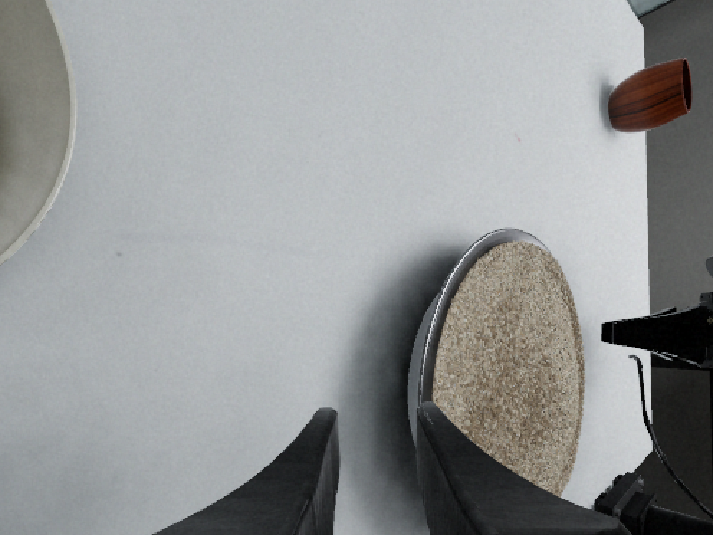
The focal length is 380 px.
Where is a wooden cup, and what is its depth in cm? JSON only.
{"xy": [628, 111], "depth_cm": 49.9}
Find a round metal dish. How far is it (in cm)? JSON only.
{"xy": [423, 377], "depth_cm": 21.1}
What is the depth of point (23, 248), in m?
0.130
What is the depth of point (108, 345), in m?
0.146
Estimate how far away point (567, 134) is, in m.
0.433
